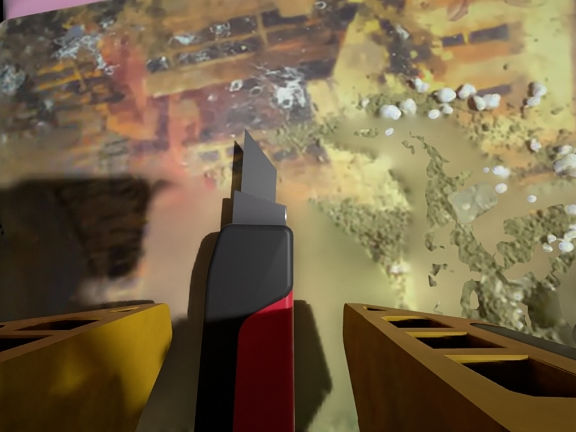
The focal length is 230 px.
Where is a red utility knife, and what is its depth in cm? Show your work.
Pixel: (260, 385)
Opposite edges: (206, 280), (293, 280)
Size in pixels = 293 - 206 = 87 px
Physical size: about 3.0 cm
Distance = focal length * physical size / size in pixels = 230 * 3.0 / 87 = 7.9 cm
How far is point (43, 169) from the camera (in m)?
0.104
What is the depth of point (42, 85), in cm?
11.0
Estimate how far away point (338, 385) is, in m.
0.089
